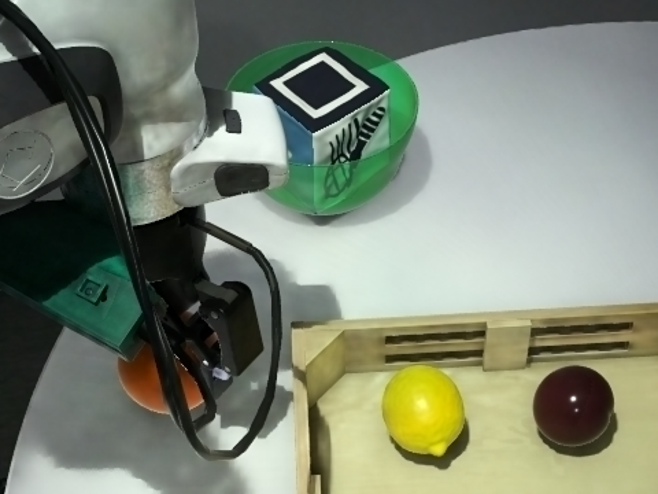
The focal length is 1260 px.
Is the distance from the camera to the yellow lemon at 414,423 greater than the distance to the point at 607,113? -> no
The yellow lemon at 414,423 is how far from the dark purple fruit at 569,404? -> 10.1 centimeters
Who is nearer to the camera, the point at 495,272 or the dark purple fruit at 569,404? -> the dark purple fruit at 569,404
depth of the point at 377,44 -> 174.0 centimeters
